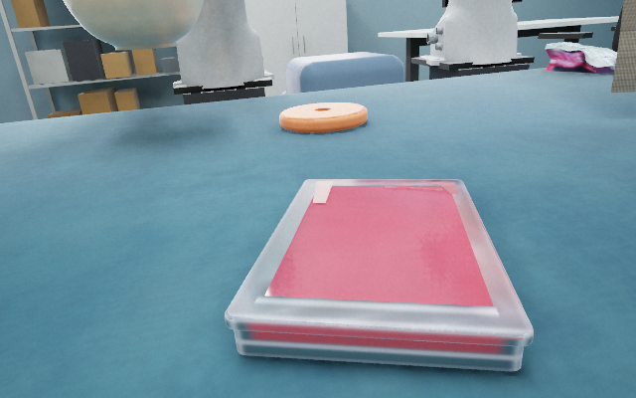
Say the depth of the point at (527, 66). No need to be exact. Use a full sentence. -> In this image, the depth of the point at (527, 66) is roughly 82 cm.
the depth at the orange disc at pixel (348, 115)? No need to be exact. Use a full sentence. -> From where the picture was taken, the orange disc at pixel (348, 115) is about 40 cm away.
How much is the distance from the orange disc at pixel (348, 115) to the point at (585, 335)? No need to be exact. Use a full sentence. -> The Euclidean distance from the orange disc at pixel (348, 115) to the point at (585, 335) measures 30 cm.
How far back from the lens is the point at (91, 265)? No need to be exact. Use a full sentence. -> The range from the camera to the point at (91, 265) is 19 cm.
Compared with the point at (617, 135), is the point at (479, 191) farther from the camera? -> no
